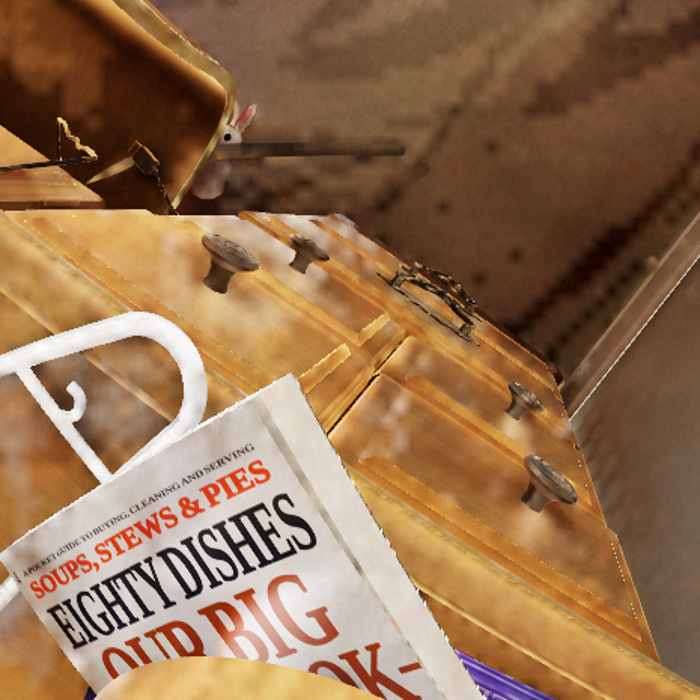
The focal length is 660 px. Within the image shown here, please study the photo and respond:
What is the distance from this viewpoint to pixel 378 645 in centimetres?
14.7

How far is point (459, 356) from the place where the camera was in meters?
0.544

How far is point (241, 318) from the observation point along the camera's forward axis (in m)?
0.298

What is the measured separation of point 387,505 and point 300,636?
6.2 cm

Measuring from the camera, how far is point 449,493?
10.10 inches

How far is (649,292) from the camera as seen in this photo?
0.800 metres

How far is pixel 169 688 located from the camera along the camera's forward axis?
0.115 meters

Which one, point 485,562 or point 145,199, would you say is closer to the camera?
point 485,562

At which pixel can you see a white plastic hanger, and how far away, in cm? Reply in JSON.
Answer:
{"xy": [60, 346], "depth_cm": 20.1}

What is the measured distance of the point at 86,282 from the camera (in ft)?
0.714

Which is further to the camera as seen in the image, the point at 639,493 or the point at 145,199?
the point at 145,199

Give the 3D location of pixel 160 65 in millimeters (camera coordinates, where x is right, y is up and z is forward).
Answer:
(-175, 251, 540)

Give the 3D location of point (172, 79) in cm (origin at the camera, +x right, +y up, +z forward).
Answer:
(-16.2, 23.7, 54.2)

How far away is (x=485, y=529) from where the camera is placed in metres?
0.247

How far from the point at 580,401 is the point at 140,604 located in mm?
721

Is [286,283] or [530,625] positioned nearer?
[530,625]

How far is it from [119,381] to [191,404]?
1.27 inches

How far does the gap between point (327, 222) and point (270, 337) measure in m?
0.460
